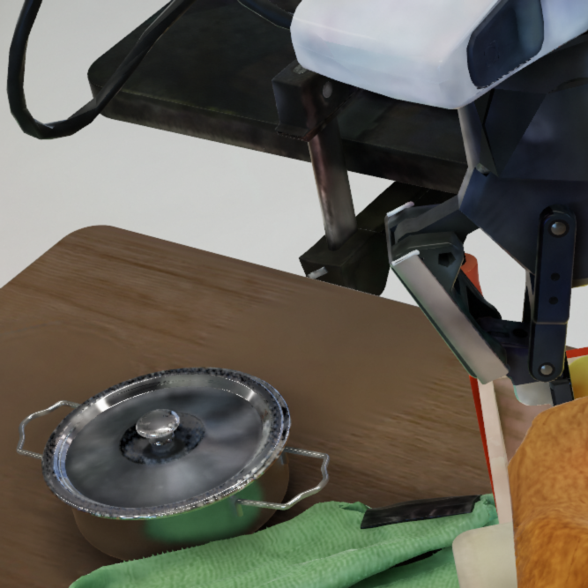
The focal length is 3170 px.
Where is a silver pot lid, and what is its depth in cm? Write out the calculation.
Pixel: (120, 448)
Endpoints: (42, 474), (282, 410)
Span in the image = √((282 - 42)² + (474 - 410)²) = 248 px
Actual span ≈ 9.8 cm
Depth = focal length · actual span / span in the image = 3170 · 9.8 / 248 = 125.3 cm
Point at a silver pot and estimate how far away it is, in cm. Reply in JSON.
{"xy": [245, 515], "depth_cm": 124.5}
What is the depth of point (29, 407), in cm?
135.5
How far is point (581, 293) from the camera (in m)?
2.669
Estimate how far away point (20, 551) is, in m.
1.273
